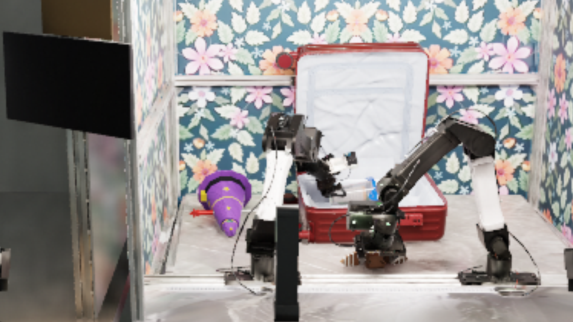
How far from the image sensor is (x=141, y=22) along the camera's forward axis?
258.6cm

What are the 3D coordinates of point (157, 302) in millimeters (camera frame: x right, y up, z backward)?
(-318, -349, -2355)

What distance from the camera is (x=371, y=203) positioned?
2.45 meters

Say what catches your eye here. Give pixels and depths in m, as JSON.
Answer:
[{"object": "purple cone", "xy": [222, 204], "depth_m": 2.878}]

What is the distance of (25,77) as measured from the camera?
2.08 meters

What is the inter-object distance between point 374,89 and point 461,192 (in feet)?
1.71

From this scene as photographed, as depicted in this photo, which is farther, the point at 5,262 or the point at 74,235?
the point at 74,235

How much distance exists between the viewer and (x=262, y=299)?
93.92 inches

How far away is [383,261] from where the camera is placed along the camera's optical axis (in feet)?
8.47

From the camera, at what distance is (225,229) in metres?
2.83

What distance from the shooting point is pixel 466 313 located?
2.33 meters

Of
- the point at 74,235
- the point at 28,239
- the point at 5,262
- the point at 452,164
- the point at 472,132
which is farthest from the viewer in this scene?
the point at 452,164

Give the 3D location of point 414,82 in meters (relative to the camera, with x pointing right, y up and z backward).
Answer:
(0.396, 0.245, -3.025)

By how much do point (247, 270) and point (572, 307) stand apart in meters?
0.80

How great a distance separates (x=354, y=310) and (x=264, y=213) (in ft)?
1.16

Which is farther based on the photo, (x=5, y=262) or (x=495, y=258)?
(x=495, y=258)

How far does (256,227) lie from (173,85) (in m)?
0.80

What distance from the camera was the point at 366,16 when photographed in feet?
10.26
